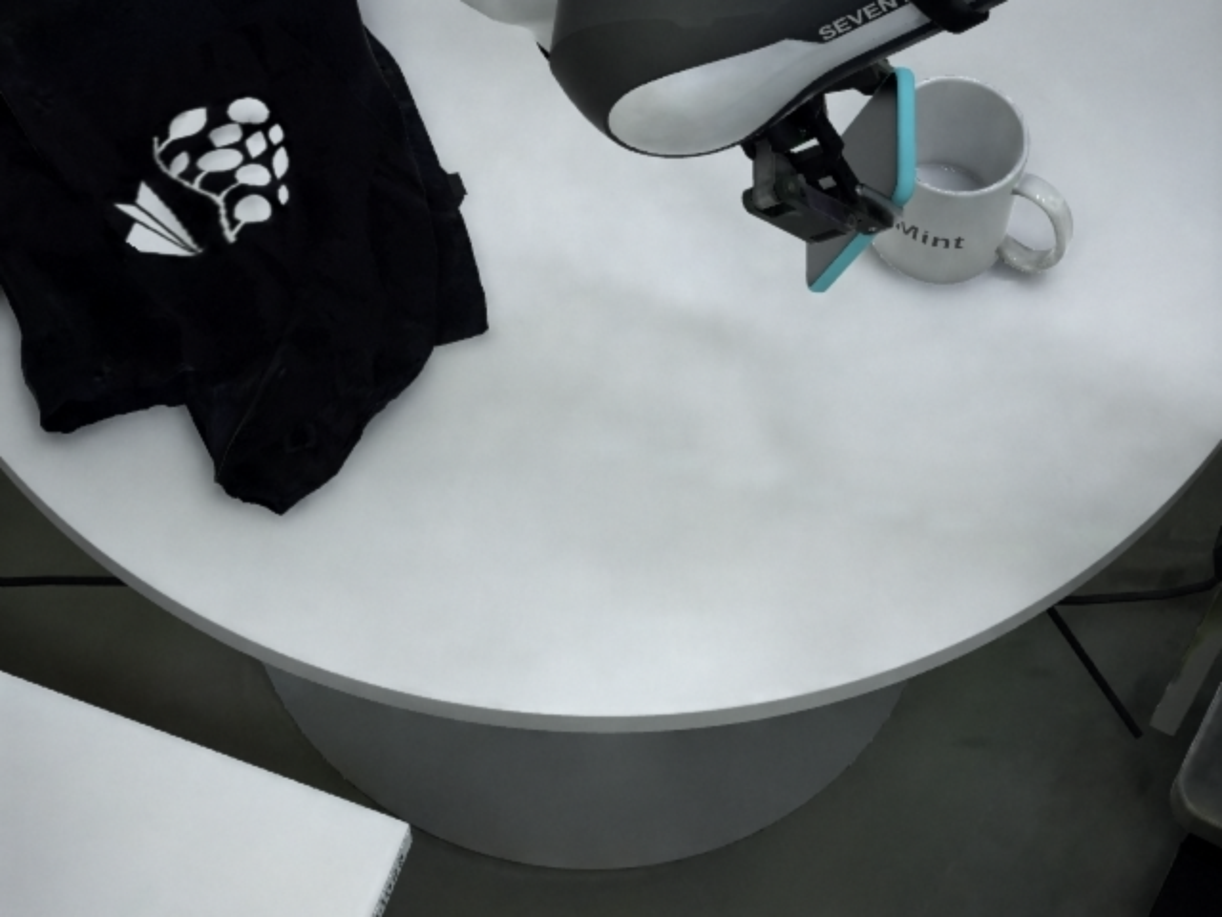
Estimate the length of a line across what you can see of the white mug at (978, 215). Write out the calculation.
Actual size ≈ 11.4 cm
Edge pixels: (961, 282), (1010, 99)
Size in pixels = √((1010 - 961)² + (282 - 99)²) = 189 px
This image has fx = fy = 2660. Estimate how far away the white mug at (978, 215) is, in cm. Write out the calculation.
Depth = focal length × actual size / size in pixels = 2660 × 11.4 / 189 = 160.4 cm
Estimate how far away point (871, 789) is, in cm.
222.3
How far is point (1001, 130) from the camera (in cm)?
155.3
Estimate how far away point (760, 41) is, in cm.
99.7
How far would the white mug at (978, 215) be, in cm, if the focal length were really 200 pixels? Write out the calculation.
Depth = focal length × actual size / size in pixels = 200 × 11.4 / 189 = 12.1 cm
